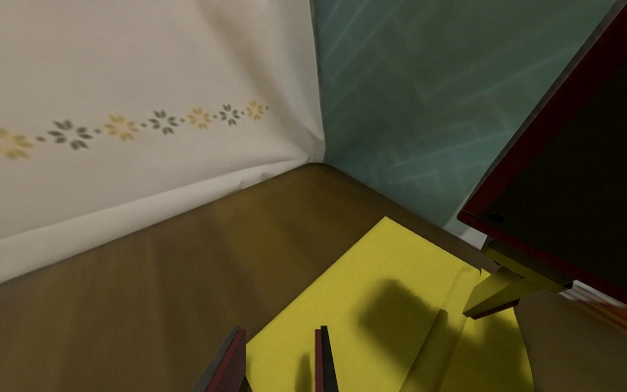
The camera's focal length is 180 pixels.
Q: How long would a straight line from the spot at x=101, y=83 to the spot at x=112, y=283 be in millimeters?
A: 210 mm
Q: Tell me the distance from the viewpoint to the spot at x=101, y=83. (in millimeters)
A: 192 mm
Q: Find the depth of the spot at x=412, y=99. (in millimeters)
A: 203 mm
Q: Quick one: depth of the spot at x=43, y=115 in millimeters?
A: 175 mm
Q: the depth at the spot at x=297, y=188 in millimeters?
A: 317 mm
